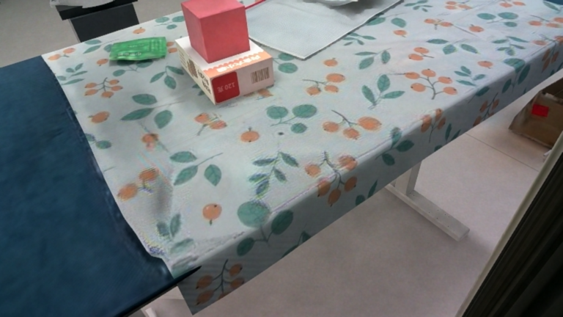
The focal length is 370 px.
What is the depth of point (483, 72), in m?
0.551
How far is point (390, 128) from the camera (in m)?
0.467
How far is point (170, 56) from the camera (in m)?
0.652
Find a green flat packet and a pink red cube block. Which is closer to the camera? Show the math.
Green flat packet: pixel (144, 52), depth ~ 65.3 cm
Pink red cube block: pixel (206, 34), depth ~ 50.0 cm
Depths: 50.0 < 65.3
Closer to the camera: pink red cube block
